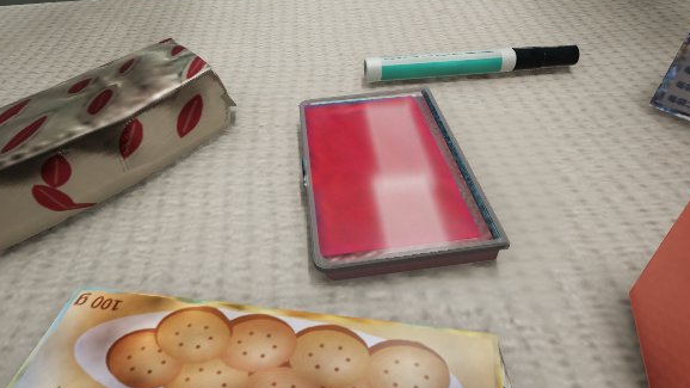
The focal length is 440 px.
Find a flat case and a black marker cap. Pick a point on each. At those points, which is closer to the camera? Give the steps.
Flat case: at (375, 158), depth ≈ 22.6 cm
Black marker cap: at (547, 54), depth ≈ 30.3 cm
Compare the depths: 22.6 < 30.3
Closer to the camera: flat case
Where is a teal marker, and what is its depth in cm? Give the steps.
Position in the image: (491, 56)
Opposite edges: (364, 70), (515, 59)
Span in the image = √((515 − 364)² + (70 − 59)²) = 151 px
Real span ≈ 10.3 cm
Depth = focal length × real span / span in the image = 440 × 10.3 / 151 = 30.0 cm
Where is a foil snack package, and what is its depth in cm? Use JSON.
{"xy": [137, 110], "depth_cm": 22.8}
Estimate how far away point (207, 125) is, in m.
0.262
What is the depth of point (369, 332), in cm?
14.5
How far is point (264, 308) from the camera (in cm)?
15.4
